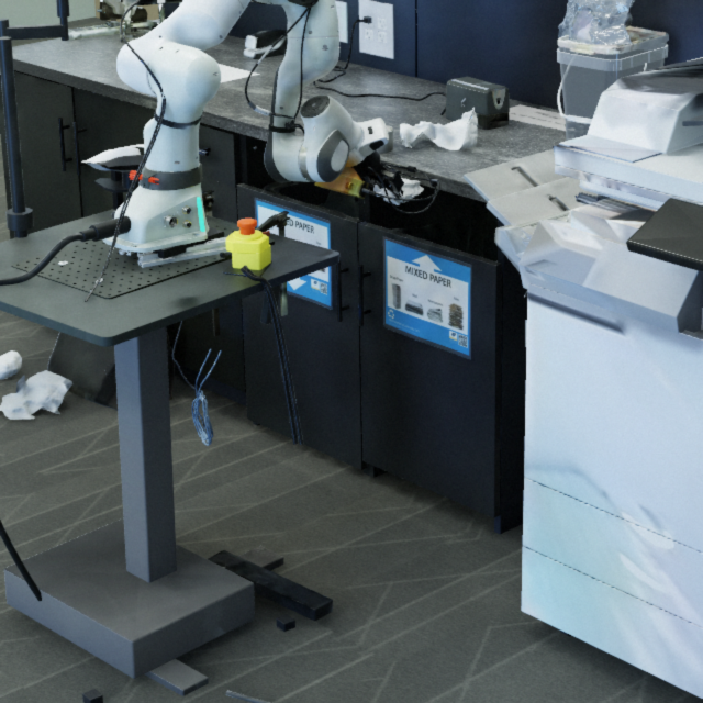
The white crumpled tissue at [448, 136] is at a depth of 4.34 meters.
The distance from the camera to the cabinet door at [445, 359] comes out to 4.31 meters.
Relative to pixel [513, 655], the wall outlet at [383, 22] is further back by 1.19 meters.
Along the camera's viewing axis, the crumpled paper at [52, 394] is 5.07 meters out.
From where the picture was taken, pixel [305, 22] is about 3.79 meters away.
Measured from the camera, the farther of pixel [35, 166] and pixel [416, 227] is pixel [35, 166].
The camera sees pixel [545, 601] at a depth of 3.86 meters.
Of the two, pixel [151, 633] and pixel [374, 43], the farther is pixel [374, 43].
